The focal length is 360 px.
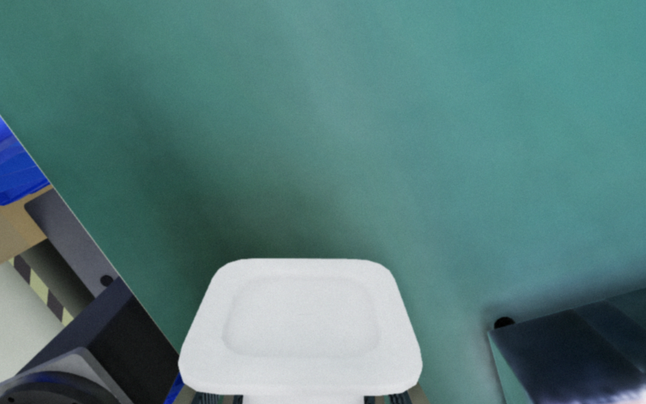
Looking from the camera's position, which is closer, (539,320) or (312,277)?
(312,277)

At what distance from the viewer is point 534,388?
213 mm

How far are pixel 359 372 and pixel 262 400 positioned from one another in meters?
0.080

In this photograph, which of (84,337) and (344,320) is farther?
(84,337)

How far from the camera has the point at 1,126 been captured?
28.2 centimetres

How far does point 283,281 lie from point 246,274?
0.059 ft

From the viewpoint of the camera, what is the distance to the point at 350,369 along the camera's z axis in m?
0.123

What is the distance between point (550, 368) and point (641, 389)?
4.1cm

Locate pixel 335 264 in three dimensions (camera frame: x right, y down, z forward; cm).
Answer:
(0.6, 3.2, 18.4)

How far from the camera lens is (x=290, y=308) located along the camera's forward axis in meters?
0.158

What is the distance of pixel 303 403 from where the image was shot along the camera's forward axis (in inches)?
7.01

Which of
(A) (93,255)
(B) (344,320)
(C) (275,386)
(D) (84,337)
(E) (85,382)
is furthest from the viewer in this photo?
(A) (93,255)

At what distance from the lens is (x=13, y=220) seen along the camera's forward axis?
69.7 centimetres

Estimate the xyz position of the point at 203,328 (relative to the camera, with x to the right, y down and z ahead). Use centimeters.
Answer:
(-4.7, 5.0, 13.9)

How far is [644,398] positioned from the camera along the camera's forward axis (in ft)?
0.620

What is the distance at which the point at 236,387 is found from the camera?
11.6 cm

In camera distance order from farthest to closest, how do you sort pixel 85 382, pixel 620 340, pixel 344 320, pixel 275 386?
1. pixel 85 382
2. pixel 620 340
3. pixel 344 320
4. pixel 275 386

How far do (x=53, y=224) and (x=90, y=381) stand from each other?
1.729ft

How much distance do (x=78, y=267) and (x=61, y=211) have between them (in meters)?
0.130

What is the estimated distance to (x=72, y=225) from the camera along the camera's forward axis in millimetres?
738

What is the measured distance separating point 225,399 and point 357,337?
0.082 metres

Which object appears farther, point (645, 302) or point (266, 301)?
point (645, 302)

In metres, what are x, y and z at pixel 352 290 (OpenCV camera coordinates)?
(0.014, 0.042, 0.171)
